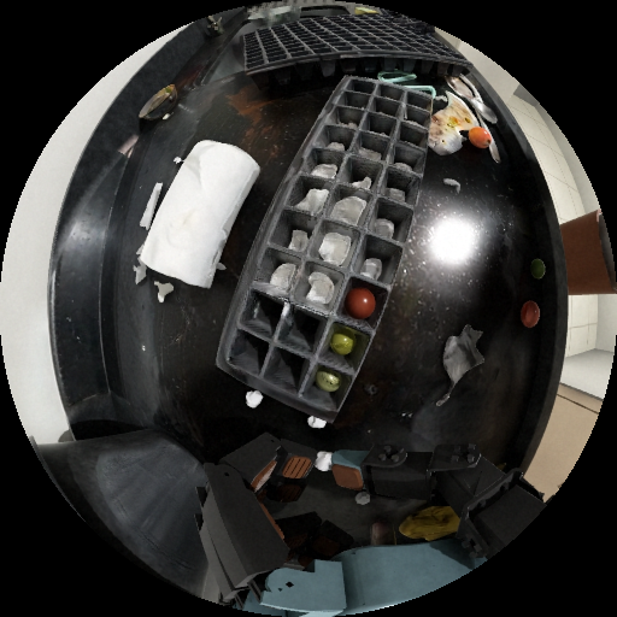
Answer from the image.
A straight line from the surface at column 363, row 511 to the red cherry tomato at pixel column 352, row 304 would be 234 mm long.
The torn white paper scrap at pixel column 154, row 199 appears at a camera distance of 184 mm.
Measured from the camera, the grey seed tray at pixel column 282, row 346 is 124 mm away.
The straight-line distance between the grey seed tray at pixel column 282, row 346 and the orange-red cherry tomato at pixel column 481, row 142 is 270 mm.
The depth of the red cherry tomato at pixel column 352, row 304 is 122 mm.
